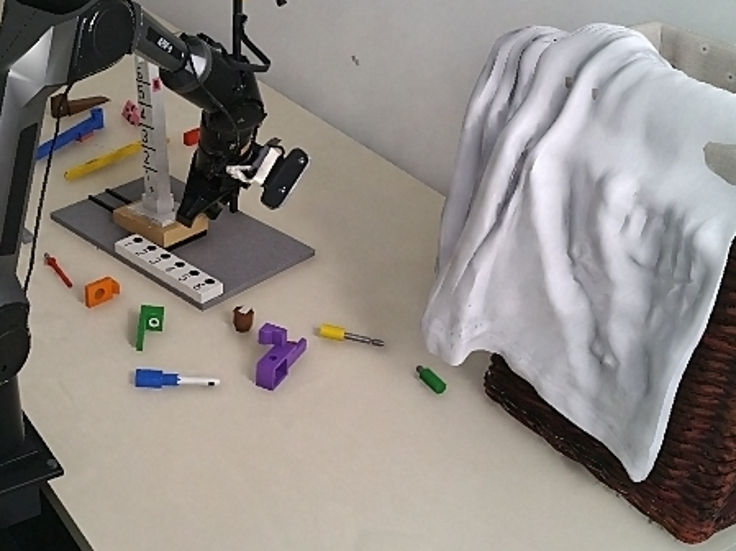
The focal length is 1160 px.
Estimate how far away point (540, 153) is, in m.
1.011
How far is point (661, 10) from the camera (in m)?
1.205
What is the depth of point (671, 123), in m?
0.931
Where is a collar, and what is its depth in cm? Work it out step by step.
Pixel: (286, 351)
Endpoints: (266, 388), (285, 329)
Size in pixels = sqrt((285 - 266)^2 + (388 - 329)^2) = 62 px
True size ≈ 6.6 cm
Depth = focal length * true size / size in pixels = 1160 * 6.6 / 62 = 123.5 cm
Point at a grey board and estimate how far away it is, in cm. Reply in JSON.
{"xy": [210, 268], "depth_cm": 139.6}
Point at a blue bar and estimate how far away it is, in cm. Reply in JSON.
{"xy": [97, 115], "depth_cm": 174.4}
